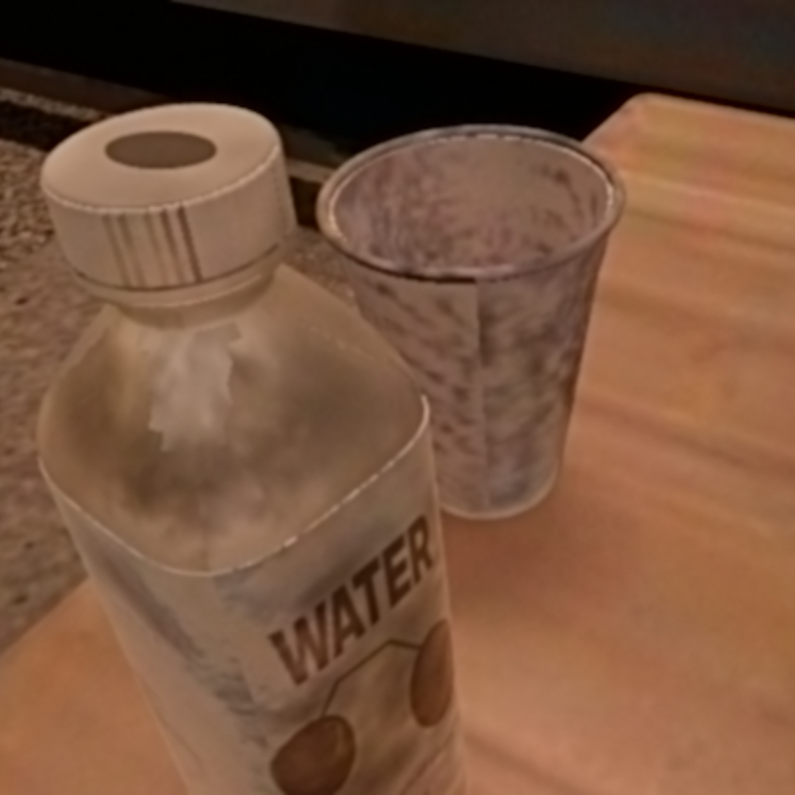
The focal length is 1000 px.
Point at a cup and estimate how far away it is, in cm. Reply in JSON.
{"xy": [493, 324], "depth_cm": 30.0}
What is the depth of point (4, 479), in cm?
108.4
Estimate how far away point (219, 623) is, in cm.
16.2
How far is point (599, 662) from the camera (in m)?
0.324
